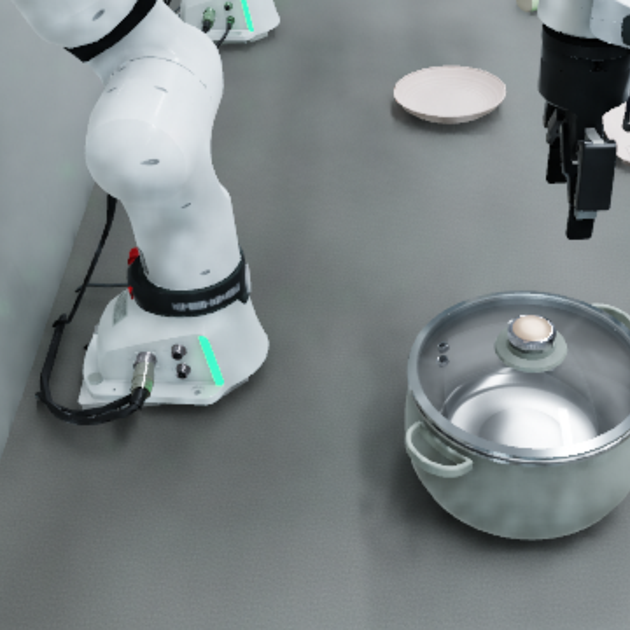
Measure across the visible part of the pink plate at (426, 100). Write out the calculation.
Actual size ≈ 20.0 cm
Edges: (394, 95), (505, 95)
Size in the image = 505 - 394 = 111 px
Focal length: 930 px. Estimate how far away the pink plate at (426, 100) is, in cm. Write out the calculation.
Depth = focal length × actual size / size in the image = 930 × 20.0 / 111 = 167.6 cm
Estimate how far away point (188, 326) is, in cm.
105.3
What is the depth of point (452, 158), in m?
1.544
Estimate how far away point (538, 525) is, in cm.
89.8
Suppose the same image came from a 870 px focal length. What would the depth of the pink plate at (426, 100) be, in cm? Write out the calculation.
Depth = focal length × actual size / size in the image = 870 × 20.0 / 111 = 156.8 cm
